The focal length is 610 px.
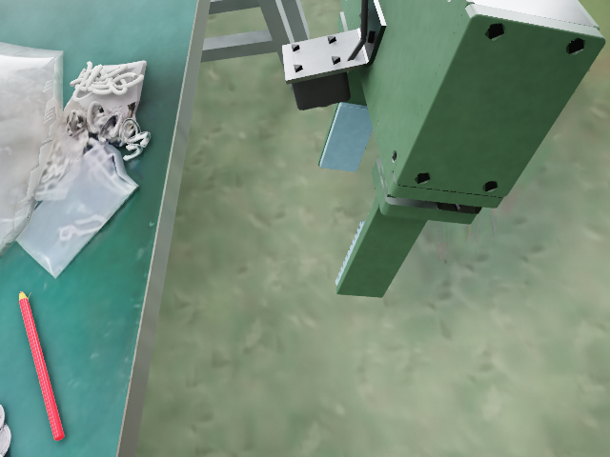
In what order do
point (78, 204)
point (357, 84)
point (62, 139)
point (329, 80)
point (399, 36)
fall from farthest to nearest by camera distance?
point (62, 139)
point (78, 204)
point (357, 84)
point (329, 80)
point (399, 36)

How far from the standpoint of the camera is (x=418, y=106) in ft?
0.644

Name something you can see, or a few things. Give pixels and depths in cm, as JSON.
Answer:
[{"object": "flat bag", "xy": [93, 203], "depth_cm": 63.2}, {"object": "red pencil", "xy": [45, 385], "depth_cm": 54.7}]

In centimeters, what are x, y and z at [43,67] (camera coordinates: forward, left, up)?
(73.5, 31.5, 19.5)

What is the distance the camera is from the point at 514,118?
19.3cm

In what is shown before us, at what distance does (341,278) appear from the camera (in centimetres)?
29.4

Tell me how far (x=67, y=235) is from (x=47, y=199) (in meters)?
0.057

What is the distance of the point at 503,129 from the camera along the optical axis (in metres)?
0.196

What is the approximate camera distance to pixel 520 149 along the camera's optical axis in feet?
0.665

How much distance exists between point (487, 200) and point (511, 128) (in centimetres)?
3.3

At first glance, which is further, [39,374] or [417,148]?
[39,374]

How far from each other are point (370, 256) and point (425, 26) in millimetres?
113

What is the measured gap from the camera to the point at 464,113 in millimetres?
190

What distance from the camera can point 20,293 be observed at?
0.602 meters

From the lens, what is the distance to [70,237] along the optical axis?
623 millimetres

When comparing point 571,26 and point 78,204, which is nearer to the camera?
point 571,26

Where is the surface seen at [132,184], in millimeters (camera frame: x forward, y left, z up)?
(635, 179, 46)

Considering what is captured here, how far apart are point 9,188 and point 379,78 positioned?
0.536 metres
